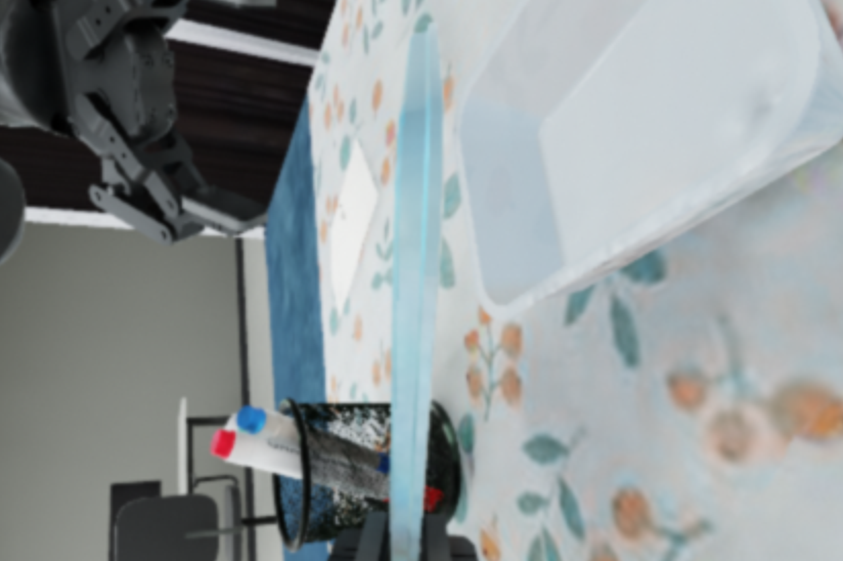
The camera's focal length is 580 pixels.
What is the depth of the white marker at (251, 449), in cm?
30.0
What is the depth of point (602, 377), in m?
0.235
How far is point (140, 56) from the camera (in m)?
0.255
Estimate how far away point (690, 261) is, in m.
0.197
